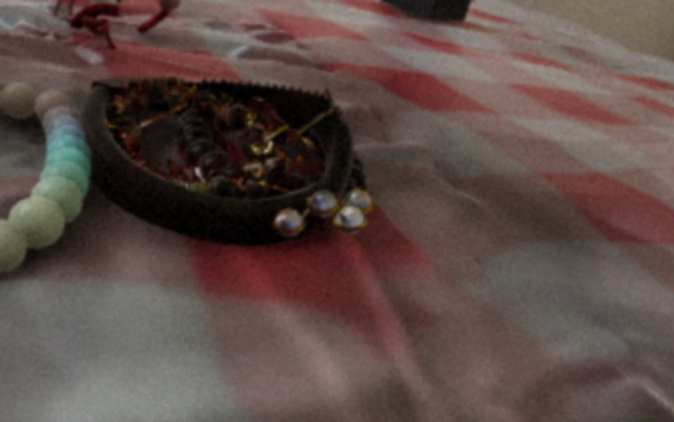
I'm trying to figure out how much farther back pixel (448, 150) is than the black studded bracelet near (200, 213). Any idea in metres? Something like 0.093 m.
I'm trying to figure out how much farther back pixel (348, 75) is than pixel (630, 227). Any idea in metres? Something like 0.086 m.
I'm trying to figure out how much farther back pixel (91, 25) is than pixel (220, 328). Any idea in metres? Something like 0.121 m.
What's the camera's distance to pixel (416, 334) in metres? Depth: 0.121 m.
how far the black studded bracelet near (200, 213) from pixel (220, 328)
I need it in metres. My estimate is 0.029 m.
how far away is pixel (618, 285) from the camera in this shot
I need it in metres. I'd estimate 0.157 m.
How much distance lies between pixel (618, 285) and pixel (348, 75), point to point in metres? About 0.164 m, straight-line.
